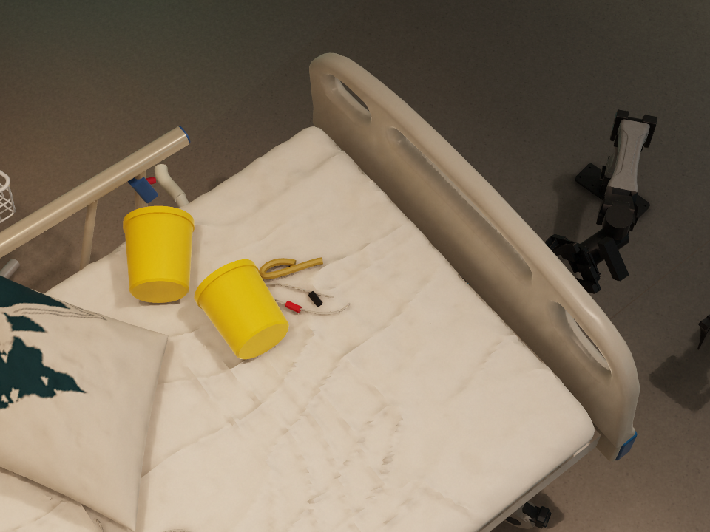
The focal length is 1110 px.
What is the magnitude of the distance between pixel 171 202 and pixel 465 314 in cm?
117.6

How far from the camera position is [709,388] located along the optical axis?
2642mm

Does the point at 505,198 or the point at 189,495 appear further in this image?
the point at 505,198

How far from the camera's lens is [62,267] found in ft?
9.477

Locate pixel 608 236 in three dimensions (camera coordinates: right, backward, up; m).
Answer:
(0.533, -2.331, 0.062)

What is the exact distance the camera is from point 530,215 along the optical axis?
2.902 meters

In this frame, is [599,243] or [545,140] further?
[545,140]

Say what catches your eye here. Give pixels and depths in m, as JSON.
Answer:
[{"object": "mustard brown bent rod", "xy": [284, 260], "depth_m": 2.113}, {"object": "cushion", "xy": [98, 380], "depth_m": 1.878}, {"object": "yellow tub", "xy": [255, 329], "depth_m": 1.938}]

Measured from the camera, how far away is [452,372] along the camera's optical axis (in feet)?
6.559

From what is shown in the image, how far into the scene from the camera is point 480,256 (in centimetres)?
208.6

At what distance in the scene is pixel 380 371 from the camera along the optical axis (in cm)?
200.8

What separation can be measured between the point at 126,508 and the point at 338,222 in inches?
27.03

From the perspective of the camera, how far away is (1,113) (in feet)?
10.318

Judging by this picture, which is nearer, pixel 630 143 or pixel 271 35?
pixel 630 143

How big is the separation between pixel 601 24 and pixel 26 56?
166.9 cm

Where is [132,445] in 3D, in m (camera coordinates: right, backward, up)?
(-0.373, -1.869, -0.300)

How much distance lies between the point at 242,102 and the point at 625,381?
63.41 inches

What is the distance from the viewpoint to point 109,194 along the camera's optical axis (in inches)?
117.86
